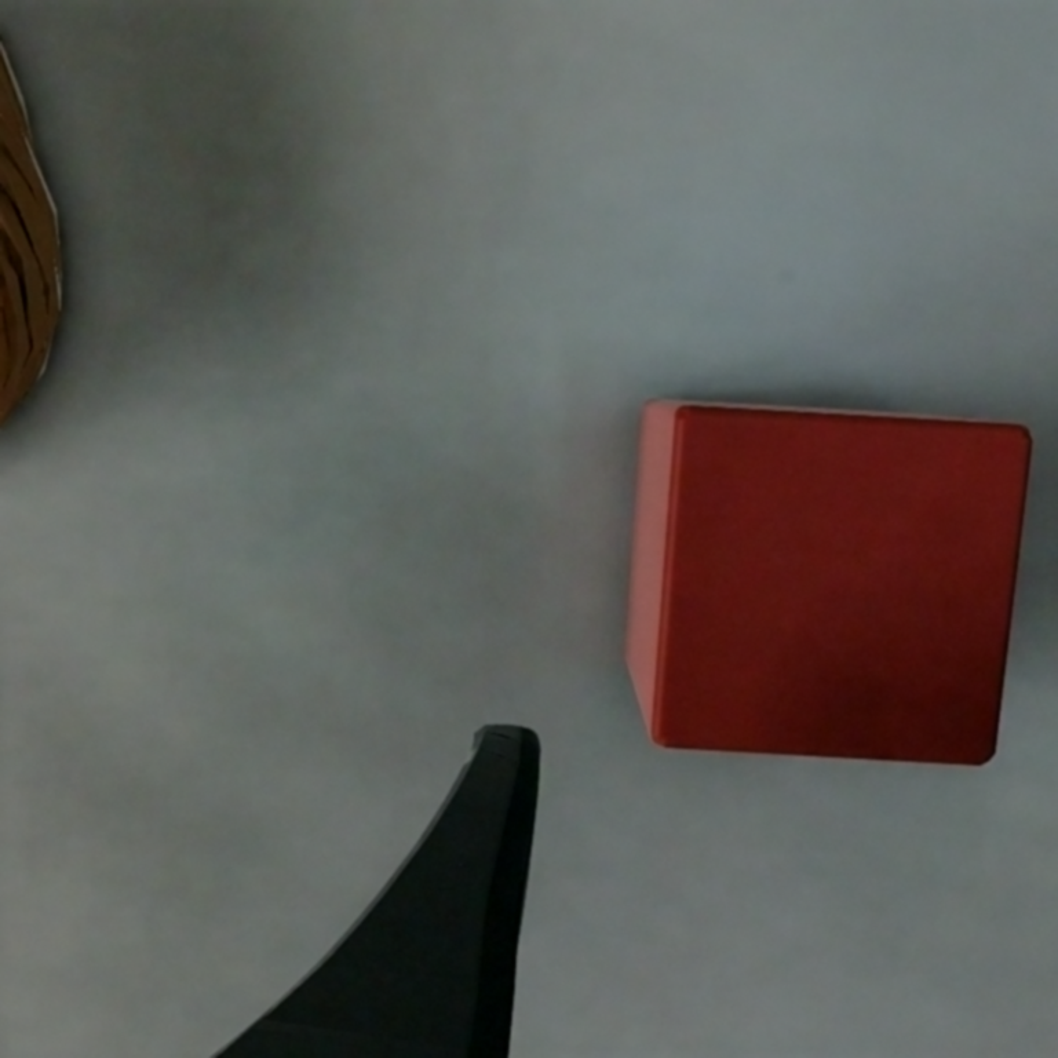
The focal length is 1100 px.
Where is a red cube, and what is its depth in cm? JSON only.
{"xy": [868, 537], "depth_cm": 15.2}
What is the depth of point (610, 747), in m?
0.21
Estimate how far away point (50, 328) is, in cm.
18.9
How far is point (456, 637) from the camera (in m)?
0.20
